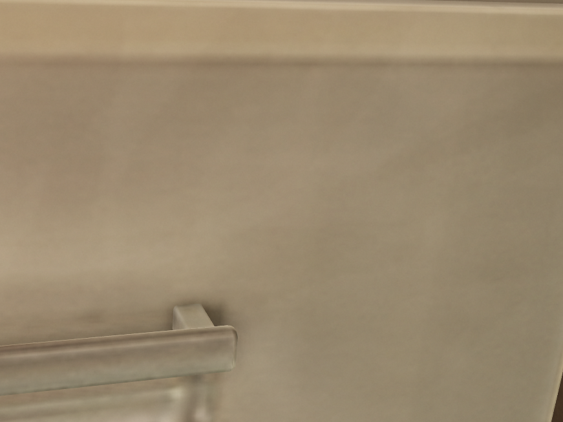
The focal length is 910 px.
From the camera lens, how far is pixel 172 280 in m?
0.243

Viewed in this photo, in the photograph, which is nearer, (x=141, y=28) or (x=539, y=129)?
(x=141, y=28)

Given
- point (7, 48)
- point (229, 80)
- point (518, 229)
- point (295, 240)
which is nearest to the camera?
point (7, 48)

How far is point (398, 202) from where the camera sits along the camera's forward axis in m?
0.259

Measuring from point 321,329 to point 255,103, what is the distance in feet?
0.238

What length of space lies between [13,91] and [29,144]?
13mm

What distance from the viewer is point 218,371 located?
0.233m

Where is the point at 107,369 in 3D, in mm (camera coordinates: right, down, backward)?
(-42, 39, -221)

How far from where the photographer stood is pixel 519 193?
274mm

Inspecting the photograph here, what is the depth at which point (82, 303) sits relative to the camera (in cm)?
23.6

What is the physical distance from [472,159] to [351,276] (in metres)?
0.048

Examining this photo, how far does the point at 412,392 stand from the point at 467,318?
0.095 feet

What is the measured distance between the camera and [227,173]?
0.237 m

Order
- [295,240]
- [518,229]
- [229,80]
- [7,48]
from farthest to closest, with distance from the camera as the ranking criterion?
[518,229] > [295,240] > [229,80] > [7,48]

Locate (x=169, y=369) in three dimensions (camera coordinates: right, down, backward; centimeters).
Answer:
(-2.8, 4.0, -22.7)

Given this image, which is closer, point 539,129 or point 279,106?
point 279,106

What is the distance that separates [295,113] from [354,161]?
0.023 metres

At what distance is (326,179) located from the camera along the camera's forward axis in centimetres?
24.8

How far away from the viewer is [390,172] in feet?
0.836

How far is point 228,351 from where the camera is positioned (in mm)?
232

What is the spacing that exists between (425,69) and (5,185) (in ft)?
0.374

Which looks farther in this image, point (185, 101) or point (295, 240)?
point (295, 240)

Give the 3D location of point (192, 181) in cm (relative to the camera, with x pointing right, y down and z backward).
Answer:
(-2.3, -0.8, -23.4)
